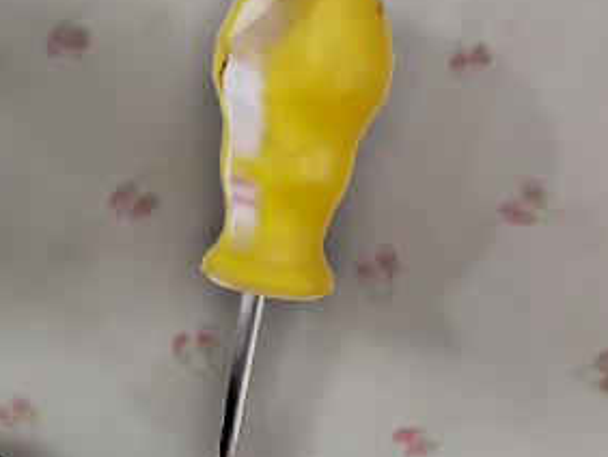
**Question:** Could you estimate how far the point at column 548, row 430 is from the camera (millimeters)? Answer in JSON.
**Answer:** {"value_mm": 196}

**Question:** Give the depth of the yellow screwdriver seen at column 296, row 37 relative to the camera. (Unit: millimeters) Answer in JSON.
**Answer:** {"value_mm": 154}

**Question:** If I'm looking through this camera, how far away is the point at column 158, row 376 (millimeters)? Answer in JSON.
**Answer:** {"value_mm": 184}

**Question:** how far is it the point at column 158, row 376 to the point at column 171, row 11
(Unit: millimeters) Answer in JSON.
**Answer:** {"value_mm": 77}

**Question:** Give me the depth of the point at column 451, row 406. (Unit: millimeters) Answer in JSON.
**Answer:** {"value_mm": 193}

**Question:** depth from camera for the point at column 171, row 11
(Unit: millimeters) Answer in JSON.
**Answer:** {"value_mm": 183}

**Question:** What's the distance to the point at column 484, row 1 from the camera position (millimeters)? Answer in JSON.
**Answer:** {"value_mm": 192}

**Question:** camera to the point at column 410, row 257 distance pls
(Unit: millimeters) Answer in JSON.
**Answer:** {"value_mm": 191}

